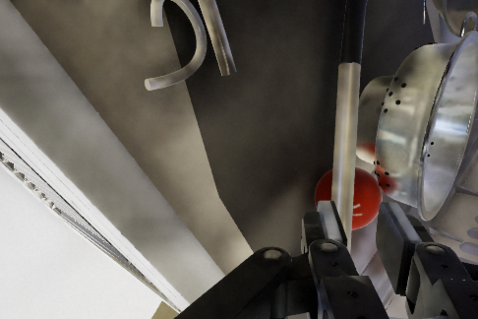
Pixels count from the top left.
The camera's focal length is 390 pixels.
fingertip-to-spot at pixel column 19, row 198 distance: 343 millimetres.
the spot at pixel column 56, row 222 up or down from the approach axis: Down.
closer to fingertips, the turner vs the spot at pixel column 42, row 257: The turner.
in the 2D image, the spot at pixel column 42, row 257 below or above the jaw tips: Below.
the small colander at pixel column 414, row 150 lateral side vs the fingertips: Right.
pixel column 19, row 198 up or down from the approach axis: Down.
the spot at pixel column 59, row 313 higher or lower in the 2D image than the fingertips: Lower.
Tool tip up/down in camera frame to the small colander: Up.
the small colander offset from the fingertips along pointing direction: 28 millimetres.
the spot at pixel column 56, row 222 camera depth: 407 millimetres.
